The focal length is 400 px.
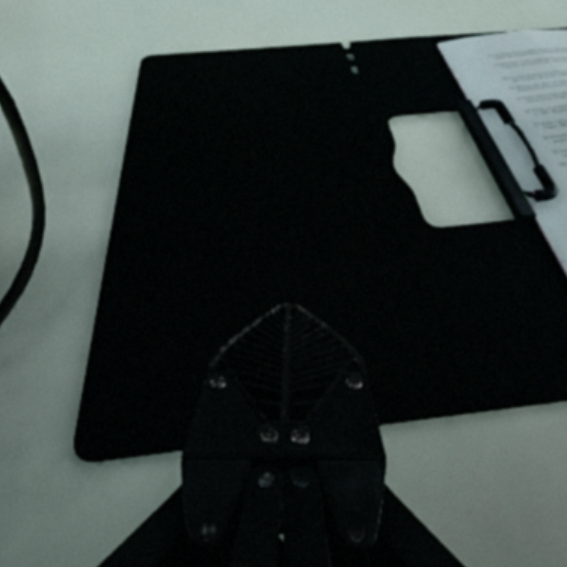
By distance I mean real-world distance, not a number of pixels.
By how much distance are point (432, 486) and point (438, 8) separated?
1.412 ft

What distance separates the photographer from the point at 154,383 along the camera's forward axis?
0.696ft

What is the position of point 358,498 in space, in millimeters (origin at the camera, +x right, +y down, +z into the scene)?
(16, 43, 89)

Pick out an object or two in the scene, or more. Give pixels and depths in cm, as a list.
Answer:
- black clipboard folder (315, 211): 25.7 cm

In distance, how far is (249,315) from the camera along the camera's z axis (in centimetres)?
22.7

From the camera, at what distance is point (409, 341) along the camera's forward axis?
0.217 m

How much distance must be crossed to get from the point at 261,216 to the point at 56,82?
0.780 ft

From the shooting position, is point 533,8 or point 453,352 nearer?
point 453,352

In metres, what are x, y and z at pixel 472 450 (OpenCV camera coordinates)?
(0.089, 0.075, 0.197)

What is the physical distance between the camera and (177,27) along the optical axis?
367 millimetres

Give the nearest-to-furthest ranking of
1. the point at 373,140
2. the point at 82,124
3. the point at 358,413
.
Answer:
the point at 358,413
the point at 373,140
the point at 82,124

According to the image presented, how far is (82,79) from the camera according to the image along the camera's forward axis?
0.332 meters

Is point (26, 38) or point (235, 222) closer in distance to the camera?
point (235, 222)

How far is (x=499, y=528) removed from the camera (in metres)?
0.183

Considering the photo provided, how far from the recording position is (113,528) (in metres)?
0.189

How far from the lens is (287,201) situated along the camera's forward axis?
26.2 centimetres

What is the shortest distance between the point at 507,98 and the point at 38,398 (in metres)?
0.370

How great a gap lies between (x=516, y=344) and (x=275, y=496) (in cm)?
17.8
